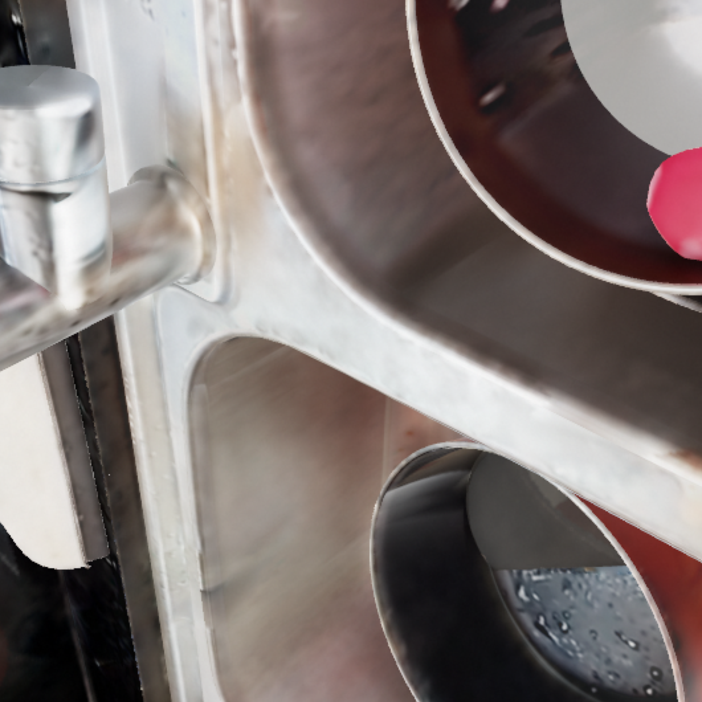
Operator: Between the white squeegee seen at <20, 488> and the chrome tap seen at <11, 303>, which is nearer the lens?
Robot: chrome tap
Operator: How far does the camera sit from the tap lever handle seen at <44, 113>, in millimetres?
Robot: 240
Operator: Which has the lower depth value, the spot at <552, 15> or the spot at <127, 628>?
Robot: spot at <552, 15>
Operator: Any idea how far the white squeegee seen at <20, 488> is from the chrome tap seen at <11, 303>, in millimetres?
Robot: 180
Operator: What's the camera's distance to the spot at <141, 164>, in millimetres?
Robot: 329
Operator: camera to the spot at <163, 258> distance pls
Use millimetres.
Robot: 305
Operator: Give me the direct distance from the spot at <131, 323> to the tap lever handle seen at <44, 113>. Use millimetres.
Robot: 153
